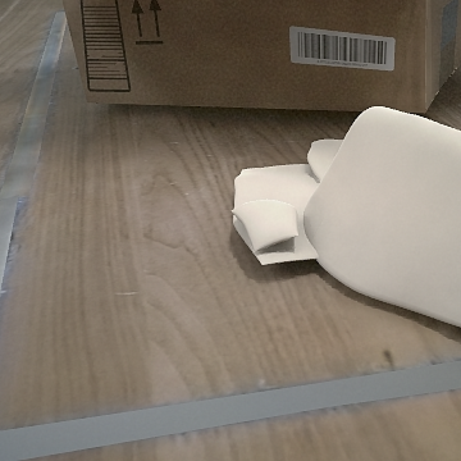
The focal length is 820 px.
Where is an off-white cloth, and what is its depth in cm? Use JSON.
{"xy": [453, 204], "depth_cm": 33.3}
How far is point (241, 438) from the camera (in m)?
0.273
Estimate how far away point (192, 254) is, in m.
0.408
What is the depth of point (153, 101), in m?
0.646
